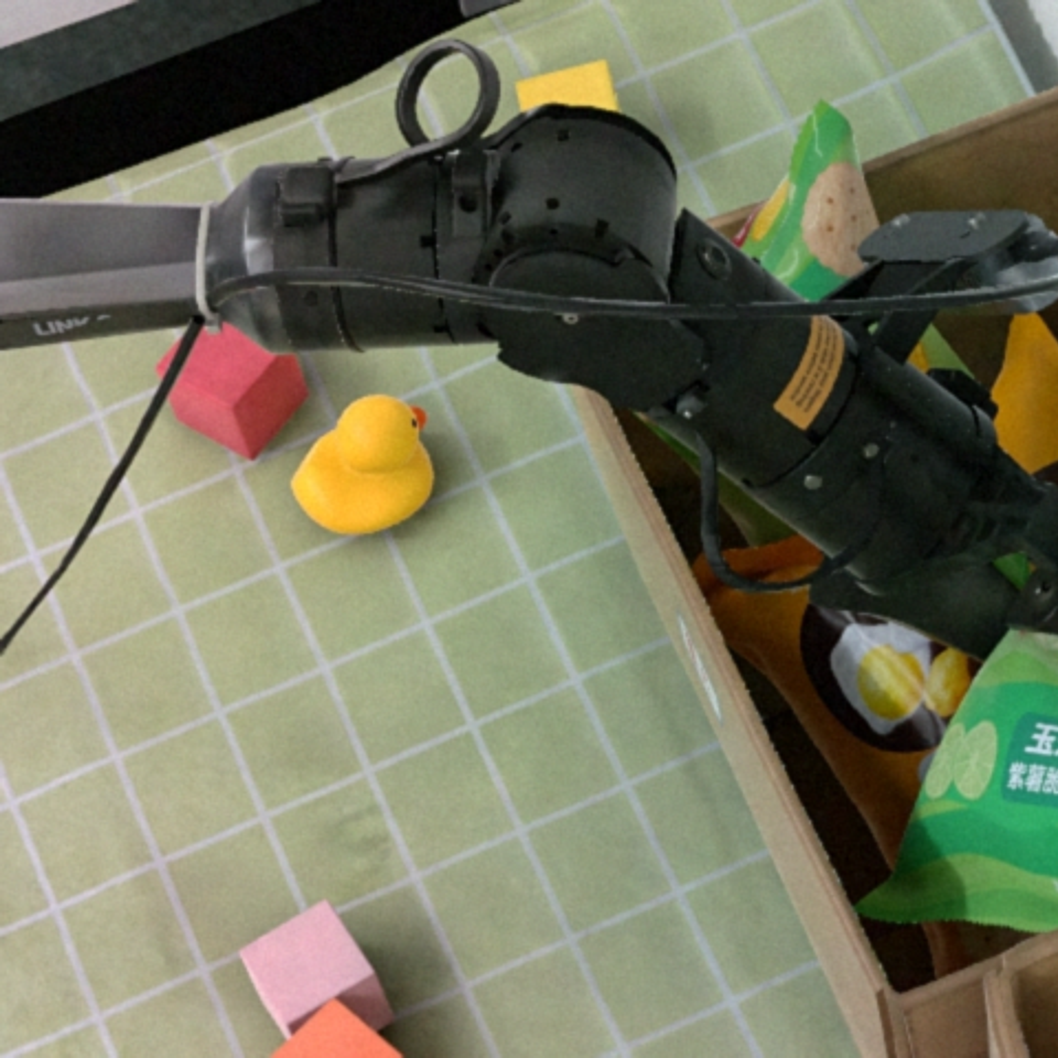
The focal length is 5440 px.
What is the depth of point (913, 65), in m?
2.037
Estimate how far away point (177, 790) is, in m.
1.906
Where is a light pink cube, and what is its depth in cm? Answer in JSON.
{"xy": [292, 973], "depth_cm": 181.9}
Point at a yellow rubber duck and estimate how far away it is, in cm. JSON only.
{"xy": [369, 450], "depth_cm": 193.0}
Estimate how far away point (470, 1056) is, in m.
1.834
